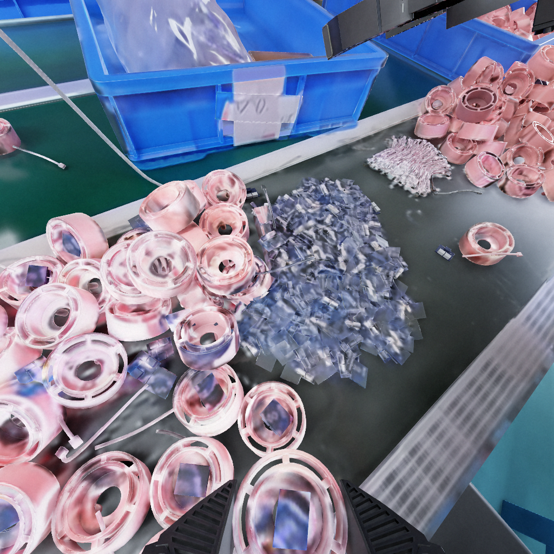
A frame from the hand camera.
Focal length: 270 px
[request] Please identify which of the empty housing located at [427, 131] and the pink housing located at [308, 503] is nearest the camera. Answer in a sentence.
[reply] The pink housing is closest.
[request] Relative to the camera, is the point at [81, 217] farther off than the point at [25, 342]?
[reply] Yes
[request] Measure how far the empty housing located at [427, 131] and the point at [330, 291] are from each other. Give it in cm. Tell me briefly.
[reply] Roughly 41.0 cm in a straight line.
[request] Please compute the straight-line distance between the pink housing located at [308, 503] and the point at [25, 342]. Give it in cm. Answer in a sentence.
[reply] I get 24.3 cm.
